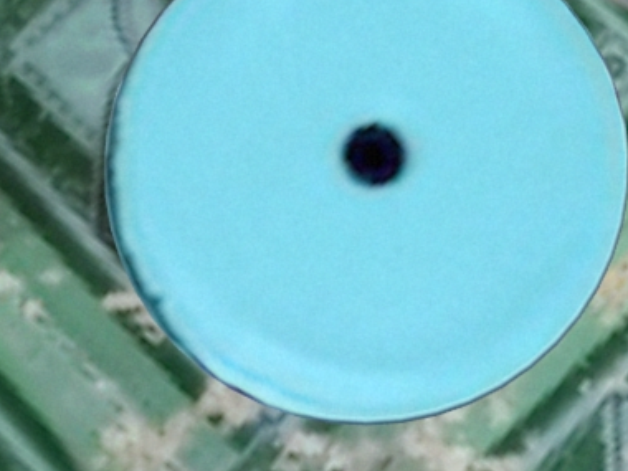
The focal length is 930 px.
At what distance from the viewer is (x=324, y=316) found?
0.621 feet

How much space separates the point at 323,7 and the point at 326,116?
24mm

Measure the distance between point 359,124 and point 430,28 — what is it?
0.026m

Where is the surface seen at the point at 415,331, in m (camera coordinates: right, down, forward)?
(0.021, 0.020, 0.188)

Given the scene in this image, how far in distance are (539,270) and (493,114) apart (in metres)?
0.034

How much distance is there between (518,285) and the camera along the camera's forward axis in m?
0.189

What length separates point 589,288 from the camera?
188 millimetres

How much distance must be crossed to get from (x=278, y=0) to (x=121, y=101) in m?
0.040

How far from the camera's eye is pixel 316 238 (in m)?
0.193

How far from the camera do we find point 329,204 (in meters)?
0.194

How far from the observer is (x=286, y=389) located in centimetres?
18.7

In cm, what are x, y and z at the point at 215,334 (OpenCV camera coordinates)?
(-2.0, 2.0, 19.0)

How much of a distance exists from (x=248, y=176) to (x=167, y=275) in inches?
1.05

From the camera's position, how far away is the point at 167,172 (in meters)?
0.197

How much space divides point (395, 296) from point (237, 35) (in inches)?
2.58

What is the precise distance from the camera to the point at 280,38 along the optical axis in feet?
0.660

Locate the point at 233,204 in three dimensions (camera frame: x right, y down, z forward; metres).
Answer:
(-0.017, -0.007, 0.195)

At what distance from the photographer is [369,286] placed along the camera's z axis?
19.0 centimetres
